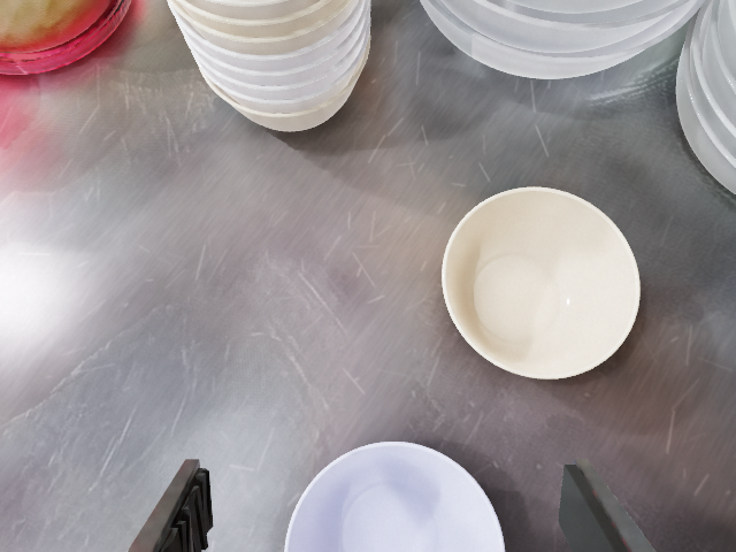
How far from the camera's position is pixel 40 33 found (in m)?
0.325

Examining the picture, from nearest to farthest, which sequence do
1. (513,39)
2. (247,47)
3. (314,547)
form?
1. (247,47)
2. (314,547)
3. (513,39)

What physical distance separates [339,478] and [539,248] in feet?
0.523

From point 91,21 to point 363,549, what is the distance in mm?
338

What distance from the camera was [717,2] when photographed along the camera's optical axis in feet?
0.890

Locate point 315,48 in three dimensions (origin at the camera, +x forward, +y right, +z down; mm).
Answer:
(242, -23, -98)

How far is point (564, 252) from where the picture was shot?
0.300 metres

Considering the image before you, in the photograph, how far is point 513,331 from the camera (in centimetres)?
29.9

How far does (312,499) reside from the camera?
248mm

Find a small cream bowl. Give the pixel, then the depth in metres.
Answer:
(506, 255), 0.309 metres

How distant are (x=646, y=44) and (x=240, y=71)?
197 millimetres

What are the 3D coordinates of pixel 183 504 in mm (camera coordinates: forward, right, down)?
(136, -45, 56)

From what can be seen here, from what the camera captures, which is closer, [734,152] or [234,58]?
[234,58]

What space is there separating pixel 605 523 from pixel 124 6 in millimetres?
375

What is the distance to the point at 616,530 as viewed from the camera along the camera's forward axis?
0.127 m

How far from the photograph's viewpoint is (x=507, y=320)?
30.1 cm

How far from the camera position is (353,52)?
0.867ft

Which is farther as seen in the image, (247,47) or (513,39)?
(513,39)
